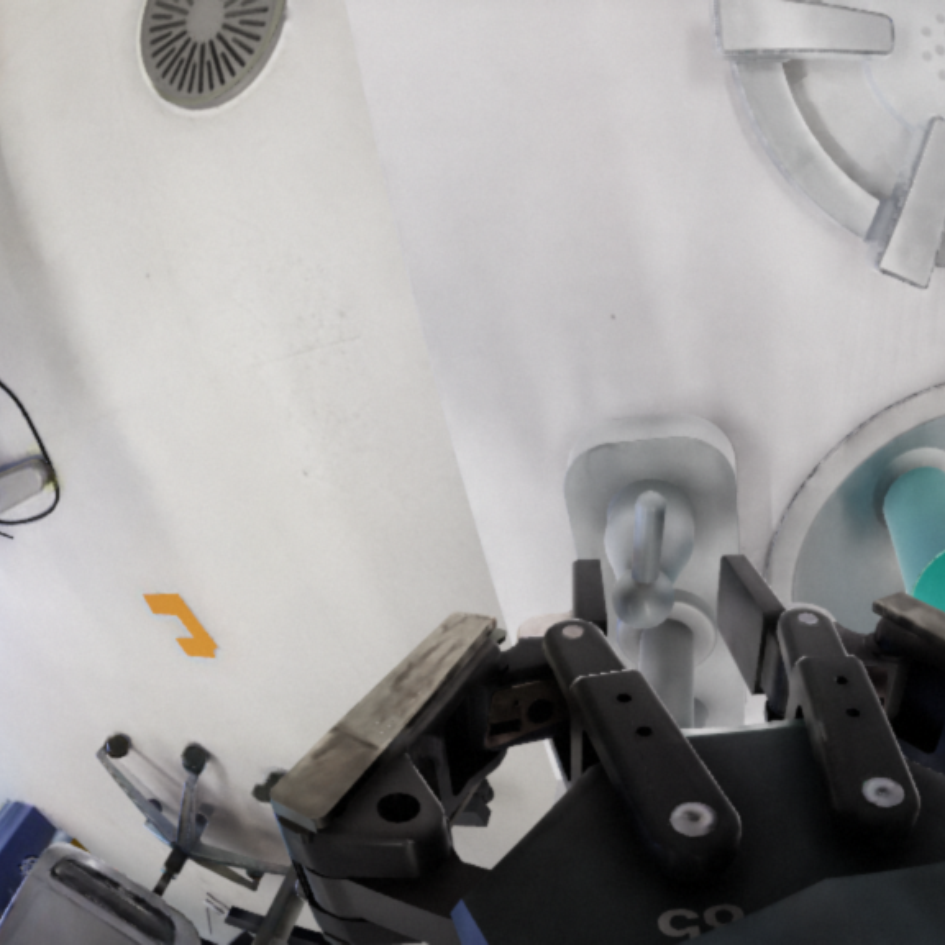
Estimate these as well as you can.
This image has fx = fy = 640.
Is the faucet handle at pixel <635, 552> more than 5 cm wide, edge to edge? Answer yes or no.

no

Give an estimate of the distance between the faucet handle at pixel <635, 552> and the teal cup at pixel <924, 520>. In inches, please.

As the crow flies, the faucet handle at pixel <635, 552> to the teal cup at pixel <924, 520> is 5.6 in.

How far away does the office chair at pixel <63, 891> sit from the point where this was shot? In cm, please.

The office chair at pixel <63, 891> sits 90.8 cm from the camera.

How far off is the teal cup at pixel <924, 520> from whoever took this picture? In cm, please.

Looking through the camera, the teal cup at pixel <924, 520> is about 23.0 cm away.

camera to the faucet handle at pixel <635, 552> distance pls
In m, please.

Seen from the camera, the faucet handle at pixel <635, 552> lies at a depth of 0.165 m.

